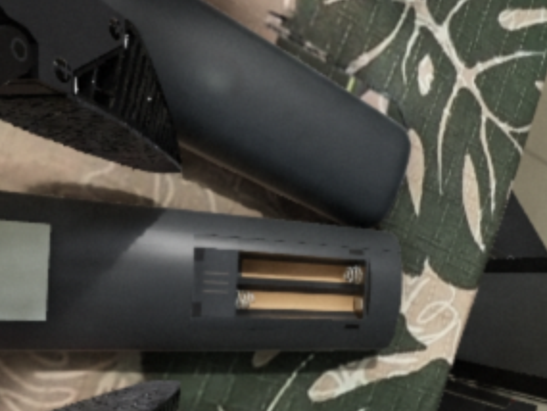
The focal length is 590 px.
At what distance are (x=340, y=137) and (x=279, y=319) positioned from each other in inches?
2.72

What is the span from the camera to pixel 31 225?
0.626 ft

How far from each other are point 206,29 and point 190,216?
0.060 m

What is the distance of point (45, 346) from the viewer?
0.191 meters

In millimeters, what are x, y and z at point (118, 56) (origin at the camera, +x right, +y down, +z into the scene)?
(-34, -33, 156)

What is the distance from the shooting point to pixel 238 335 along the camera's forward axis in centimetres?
20.2

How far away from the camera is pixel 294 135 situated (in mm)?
213

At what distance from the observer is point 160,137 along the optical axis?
0.178m

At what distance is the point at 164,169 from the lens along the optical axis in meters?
0.200

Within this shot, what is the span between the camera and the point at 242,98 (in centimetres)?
20.8

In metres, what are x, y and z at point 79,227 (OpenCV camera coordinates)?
(-0.056, 0.008, 0.194)

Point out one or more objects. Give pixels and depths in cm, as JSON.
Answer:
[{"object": "black remote", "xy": [10, 265], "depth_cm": 18.6}]

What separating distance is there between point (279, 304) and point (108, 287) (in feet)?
0.188

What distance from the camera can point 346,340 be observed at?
21.5 centimetres

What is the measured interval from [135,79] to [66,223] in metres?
0.055
